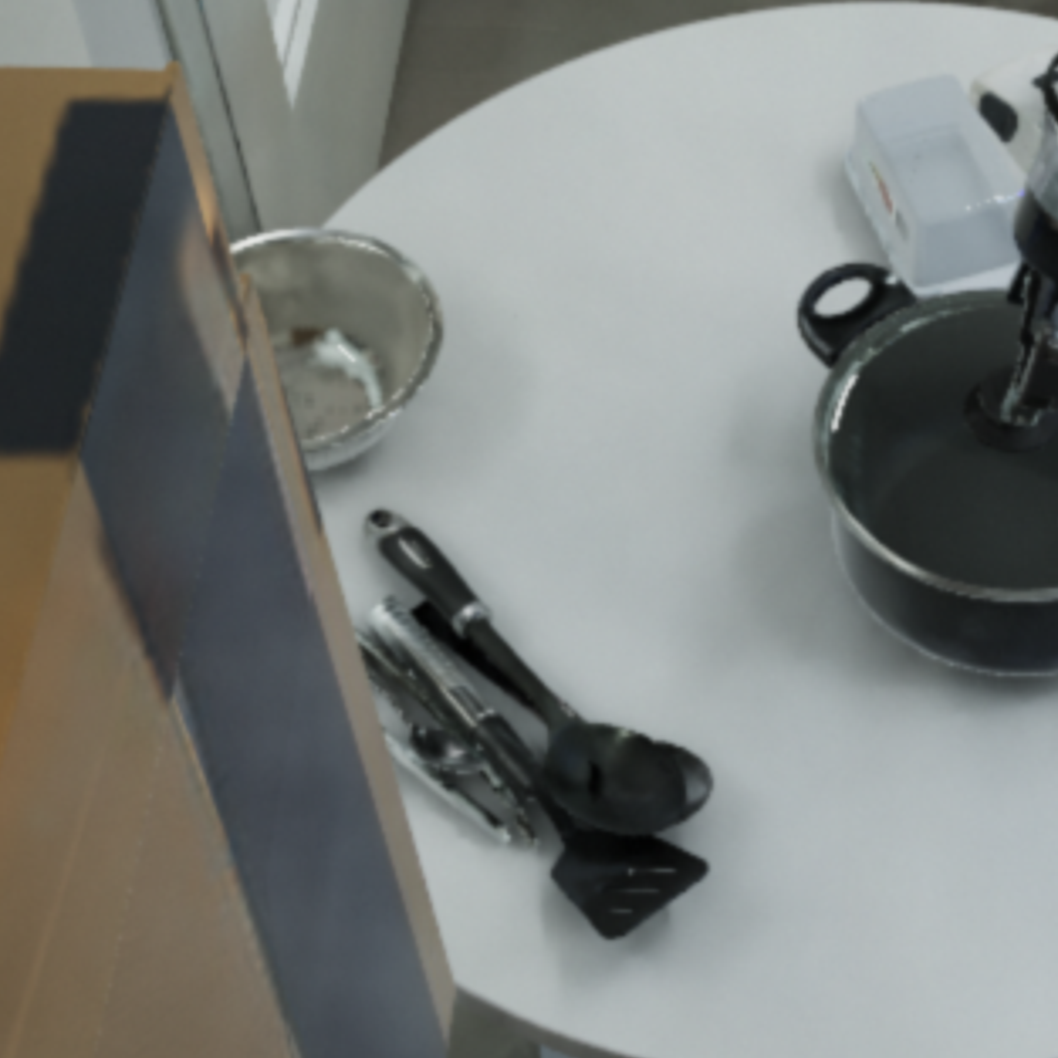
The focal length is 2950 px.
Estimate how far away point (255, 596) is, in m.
1.106
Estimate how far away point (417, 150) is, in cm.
217.8
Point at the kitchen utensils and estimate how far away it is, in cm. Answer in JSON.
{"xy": [589, 856], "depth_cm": 176.1}
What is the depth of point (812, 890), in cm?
176.6
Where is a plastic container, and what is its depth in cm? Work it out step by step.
Location: (944, 224)
Edges: (890, 88), (983, 273)
Apparent span = √((983 − 890)² + (273 − 88)²) = 207 px
Real span ≈ 15.1 cm
Distance = focal length × real span ÷ apparent span = 2950 × 15.1 ÷ 207 = 215.2 cm
